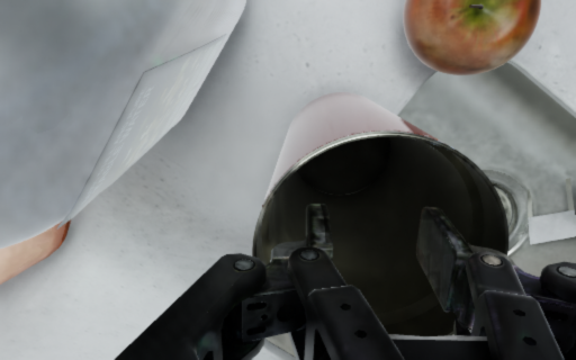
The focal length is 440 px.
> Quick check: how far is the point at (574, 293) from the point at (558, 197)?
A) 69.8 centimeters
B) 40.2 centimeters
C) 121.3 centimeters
B) 40.2 centimeters
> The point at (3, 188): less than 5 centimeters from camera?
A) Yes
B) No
B) No
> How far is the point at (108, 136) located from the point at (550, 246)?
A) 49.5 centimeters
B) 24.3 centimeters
A) 49.5 centimeters
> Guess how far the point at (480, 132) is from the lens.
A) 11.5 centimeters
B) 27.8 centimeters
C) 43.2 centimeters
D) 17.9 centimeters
C) 43.2 centimeters
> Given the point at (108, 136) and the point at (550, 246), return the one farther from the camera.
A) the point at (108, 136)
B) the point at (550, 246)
B) the point at (550, 246)
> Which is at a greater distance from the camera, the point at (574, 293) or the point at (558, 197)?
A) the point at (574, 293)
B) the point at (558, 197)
B) the point at (558, 197)
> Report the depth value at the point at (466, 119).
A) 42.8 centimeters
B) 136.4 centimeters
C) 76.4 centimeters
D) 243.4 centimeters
A) 42.8 centimeters
